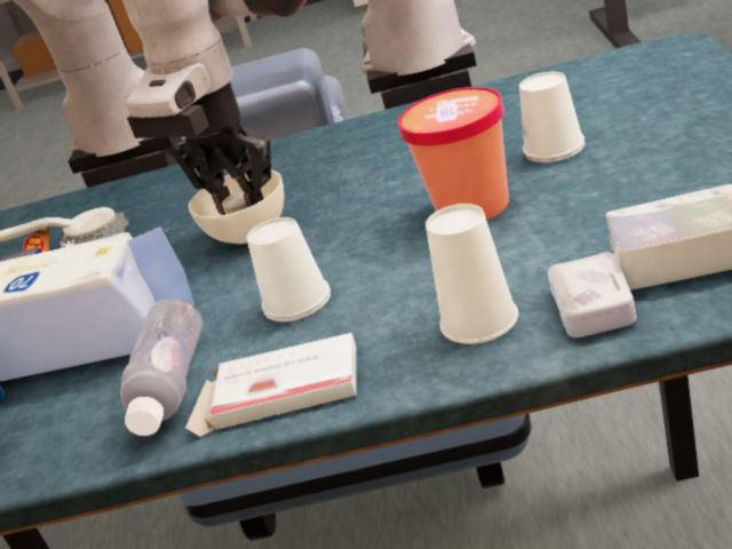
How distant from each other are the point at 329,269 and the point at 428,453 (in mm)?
630

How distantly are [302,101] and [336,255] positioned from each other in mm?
542

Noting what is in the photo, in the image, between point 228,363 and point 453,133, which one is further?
point 453,133

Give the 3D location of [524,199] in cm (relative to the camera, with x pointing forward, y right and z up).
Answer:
(108.6, 18.0, 8.5)

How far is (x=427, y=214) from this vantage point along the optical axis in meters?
1.117

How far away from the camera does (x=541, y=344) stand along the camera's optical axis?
854 millimetres

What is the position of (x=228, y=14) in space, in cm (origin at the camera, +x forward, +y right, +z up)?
(108.9, -15.7, 29.6)

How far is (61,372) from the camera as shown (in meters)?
1.031

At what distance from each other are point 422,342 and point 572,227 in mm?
226

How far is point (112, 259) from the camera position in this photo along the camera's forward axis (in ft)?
3.257

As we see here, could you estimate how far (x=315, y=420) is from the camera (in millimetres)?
847

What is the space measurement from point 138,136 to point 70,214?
1.245ft

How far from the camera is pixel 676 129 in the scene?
3.718ft

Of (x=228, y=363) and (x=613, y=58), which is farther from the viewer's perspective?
(x=613, y=58)

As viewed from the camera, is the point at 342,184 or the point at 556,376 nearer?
the point at 556,376

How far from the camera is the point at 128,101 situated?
41.11 inches

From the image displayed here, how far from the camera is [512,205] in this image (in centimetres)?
108.2
